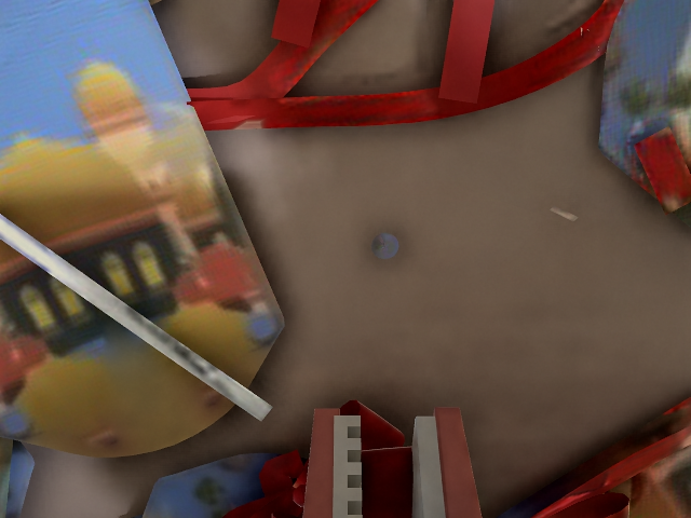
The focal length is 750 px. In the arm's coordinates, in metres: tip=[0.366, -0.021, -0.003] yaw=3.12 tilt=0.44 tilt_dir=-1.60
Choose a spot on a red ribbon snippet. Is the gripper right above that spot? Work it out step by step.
Red ribbon snippet: pixel (662, 148)
Going straight down, the gripper lands at: (377, 372)
Gap right in the picture: about 0.048 m
Gap up in the picture: about 0.045 m
Picture right, in the arm's axes = (cos(yaw), sin(yaw)) = (cos(3.12), sin(3.12)) = (-1.000, 0.022)
Picture up, in the arm's axes = (-sin(yaw), cos(yaw)) = (-0.022, -1.000)
Move = gap right * picture right + gap up * picture up = 0.048 * (-1.000, 0.022) + 0.045 * (-0.022, -1.000) = (-0.049, -0.044) m
Target = tip + move = (0.366, -0.021) + (-0.049, -0.044) = (0.317, -0.065) m
Length of the move = sqrt((-0.049)^2 + (-0.044)^2) = 0.066 m
Lined up (within 0.02 m)? 0.066 >= 0.02, so no
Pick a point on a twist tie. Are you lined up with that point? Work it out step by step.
Twist tie: pixel (214, 375)
Going straight down, the gripper lands at: (377, 372)
Gap right in the picture: about -0.030 m
Gap up in the picture: about 0.003 m
Picture right, in the arm's axes = (cos(yaw), sin(yaw)) = (cos(3.12), sin(3.12)) = (-1.000, 0.022)
Picture up, in the arm's axes = (-sin(yaw), cos(yaw)) = (-0.022, -1.000)
Move = gap right * picture right + gap up * picture up = -0.030 * (-1.000, 0.022) + 0.003 * (-0.022, -1.000) = (0.030, -0.004) m
Target = tip + move = (0.366, -0.021) + (0.030, -0.004) = (0.396, -0.025) m
Length of the move = sqrt(0.030^2 + (-0.004)^2) = 0.030 m
Lined up (within 0.02 m)? 0.030 >= 0.02, so no
